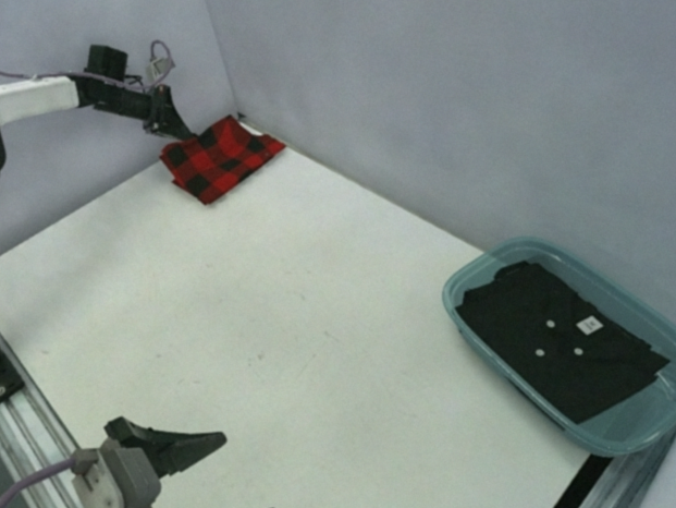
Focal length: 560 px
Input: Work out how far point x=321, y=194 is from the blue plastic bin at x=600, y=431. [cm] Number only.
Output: 68.6
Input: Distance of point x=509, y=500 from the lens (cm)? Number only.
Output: 70.9
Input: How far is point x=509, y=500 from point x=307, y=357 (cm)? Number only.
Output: 36.4
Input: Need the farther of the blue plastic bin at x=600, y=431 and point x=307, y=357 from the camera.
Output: point x=307, y=357
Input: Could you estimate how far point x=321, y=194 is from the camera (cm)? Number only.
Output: 117.8
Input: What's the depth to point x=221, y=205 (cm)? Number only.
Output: 120.1
